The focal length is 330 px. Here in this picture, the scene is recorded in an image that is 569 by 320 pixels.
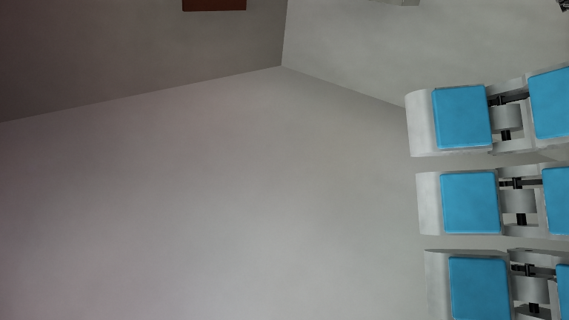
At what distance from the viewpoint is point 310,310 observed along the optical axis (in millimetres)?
1483

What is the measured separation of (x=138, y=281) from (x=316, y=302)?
835mm

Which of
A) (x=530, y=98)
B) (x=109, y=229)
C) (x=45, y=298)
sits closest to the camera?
(x=530, y=98)

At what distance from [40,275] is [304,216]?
53.96 inches

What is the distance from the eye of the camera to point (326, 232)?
1937 millimetres

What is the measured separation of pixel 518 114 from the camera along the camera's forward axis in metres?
0.121

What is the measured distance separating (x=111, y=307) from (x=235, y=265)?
1.849 ft

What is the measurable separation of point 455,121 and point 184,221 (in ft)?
6.274

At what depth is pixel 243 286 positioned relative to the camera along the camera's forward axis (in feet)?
5.102

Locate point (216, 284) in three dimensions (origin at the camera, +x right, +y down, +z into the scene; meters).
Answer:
(-0.323, 0.591, 1.550)

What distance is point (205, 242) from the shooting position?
176.4 centimetres

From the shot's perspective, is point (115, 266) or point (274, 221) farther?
point (274, 221)

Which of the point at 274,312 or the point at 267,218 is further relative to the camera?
the point at 267,218

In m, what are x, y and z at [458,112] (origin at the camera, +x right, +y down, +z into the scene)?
(0.063, -0.017, 0.118)

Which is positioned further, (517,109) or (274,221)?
(274,221)

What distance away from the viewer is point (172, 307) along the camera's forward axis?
142.3 cm

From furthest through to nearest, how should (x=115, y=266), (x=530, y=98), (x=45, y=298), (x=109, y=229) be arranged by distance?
1. (x=109, y=229)
2. (x=115, y=266)
3. (x=45, y=298)
4. (x=530, y=98)

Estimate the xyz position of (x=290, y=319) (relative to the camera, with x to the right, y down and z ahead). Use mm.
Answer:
(28, 705, 1436)

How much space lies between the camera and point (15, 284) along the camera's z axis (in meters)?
1.437

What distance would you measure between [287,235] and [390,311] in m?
0.658

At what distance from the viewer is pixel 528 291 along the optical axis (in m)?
0.118

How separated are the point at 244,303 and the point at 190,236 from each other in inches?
20.21

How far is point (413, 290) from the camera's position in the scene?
64.67 inches
